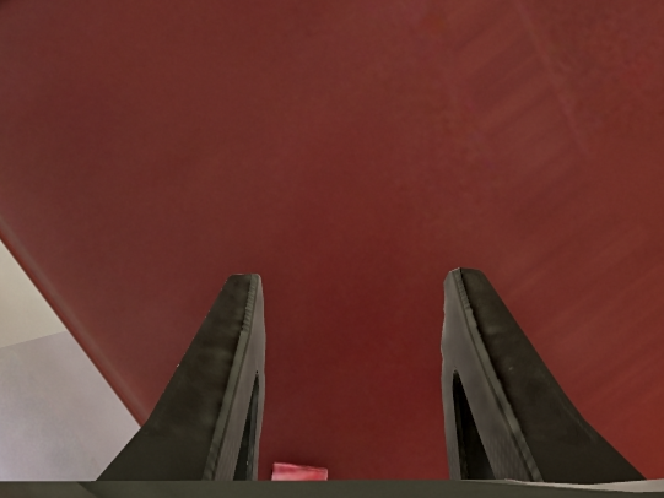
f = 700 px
1. So how far away from us is the spot at pixel x=102, y=36 in this picture? In centimeters, please. Round it. Return JSON.
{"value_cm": 18}
2. Range to the spot at pixel x=365, y=41? In centimeters, please. Round it. Return JSON.
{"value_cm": 18}
3. How far apart, point to point, are the spot at pixel x=102, y=36 and the spot at pixel x=68, y=218? In centimeters, please. Round it. Return JSON.
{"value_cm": 5}
4. Is the spot at pixel x=141, y=288 less than 30cm from the camera? Return JSON.
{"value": true}
5. What's the distance to the spot at pixel x=264, y=266 from the camera position? In centimeters, please. Round it. Return JSON.
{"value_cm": 19}
6. Let me know the depth of the spot at pixel x=377, y=4. In centimeters, please. Round it. Return JSON.
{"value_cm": 18}
7. If you stretched a string from the spot at pixel x=141, y=288 straight to the spot at pixel x=377, y=4, how long would it be? In centimeters, please. Round it. Return JSON.
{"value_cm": 10}
